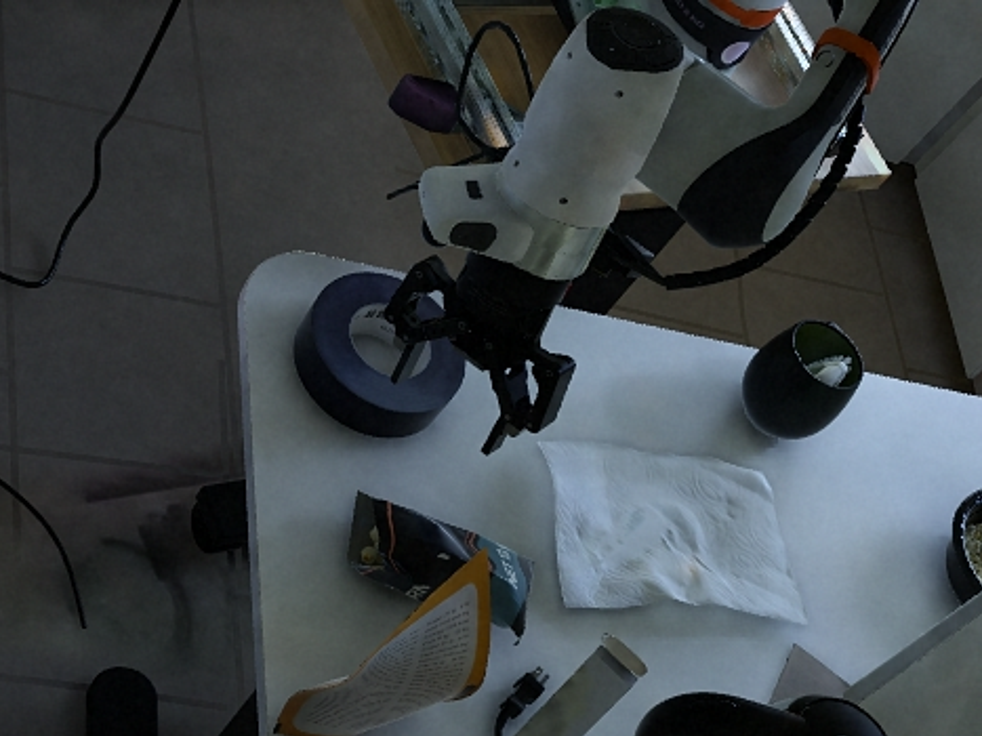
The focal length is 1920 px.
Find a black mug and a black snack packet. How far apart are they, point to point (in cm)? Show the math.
Black mug: pixel (772, 409), depth ≈ 193.5 cm
Black snack packet: pixel (413, 570), depth ≈ 163.5 cm
Gap in the image plane ≈ 38.1 cm
Depth gap = 193.5 - 163.5 = 30.0 cm
Distance = sqrt(gap in the image plane^2 + depth gap^2) = sqrt(38.1^2 + 30.0^2) = 48.5 cm
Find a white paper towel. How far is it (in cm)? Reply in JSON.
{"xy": [720, 537], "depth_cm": 188.7}
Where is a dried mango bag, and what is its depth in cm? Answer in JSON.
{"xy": [446, 652], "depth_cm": 149.6}
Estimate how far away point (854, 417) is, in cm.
207.2
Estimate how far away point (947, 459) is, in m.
2.108
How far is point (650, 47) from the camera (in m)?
1.259
